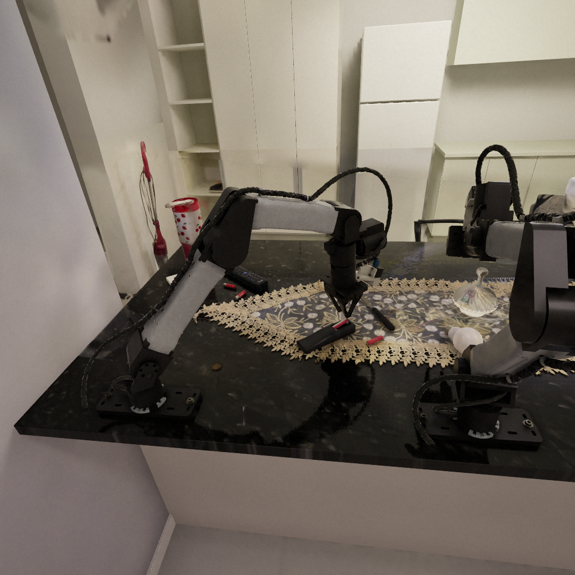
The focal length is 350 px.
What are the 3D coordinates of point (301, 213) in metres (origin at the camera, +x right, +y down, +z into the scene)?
(0.026, -0.137, 0.649)

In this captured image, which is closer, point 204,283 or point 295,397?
point 204,283

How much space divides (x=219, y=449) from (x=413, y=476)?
0.693 m

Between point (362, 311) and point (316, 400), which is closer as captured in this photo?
point (316, 400)

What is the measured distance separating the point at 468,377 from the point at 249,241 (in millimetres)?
413

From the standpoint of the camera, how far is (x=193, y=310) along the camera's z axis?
2.105 feet

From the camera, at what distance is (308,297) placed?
1024 mm

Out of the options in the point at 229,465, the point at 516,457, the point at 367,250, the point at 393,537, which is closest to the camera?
the point at 516,457

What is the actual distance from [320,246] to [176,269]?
52.8 cm

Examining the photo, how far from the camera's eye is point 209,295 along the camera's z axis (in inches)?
42.10

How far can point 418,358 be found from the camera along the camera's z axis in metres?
0.786

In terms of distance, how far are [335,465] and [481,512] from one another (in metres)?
0.490

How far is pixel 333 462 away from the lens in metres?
1.059

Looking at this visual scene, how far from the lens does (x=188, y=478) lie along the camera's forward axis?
1210 mm

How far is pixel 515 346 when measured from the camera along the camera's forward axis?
16.26 inches

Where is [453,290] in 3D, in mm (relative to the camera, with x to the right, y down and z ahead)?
(482, 7, 1018)

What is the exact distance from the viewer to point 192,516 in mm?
1349
